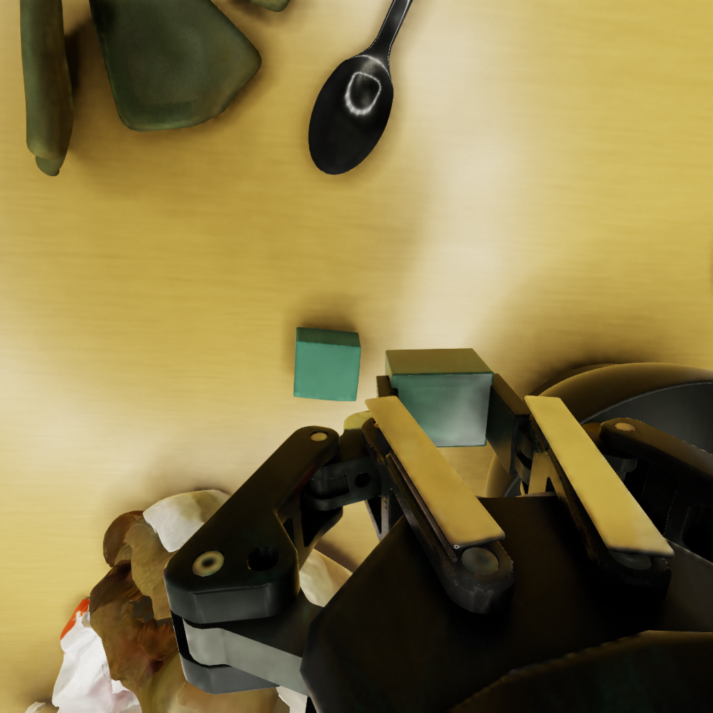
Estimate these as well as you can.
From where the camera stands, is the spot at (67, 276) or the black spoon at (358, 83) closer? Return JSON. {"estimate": "black spoon at (358, 83)"}
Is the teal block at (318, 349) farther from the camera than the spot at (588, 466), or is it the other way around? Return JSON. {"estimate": "teal block at (318, 349)"}
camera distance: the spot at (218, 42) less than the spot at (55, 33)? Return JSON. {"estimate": false}
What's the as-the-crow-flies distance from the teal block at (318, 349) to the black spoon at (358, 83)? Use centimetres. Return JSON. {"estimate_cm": 12}
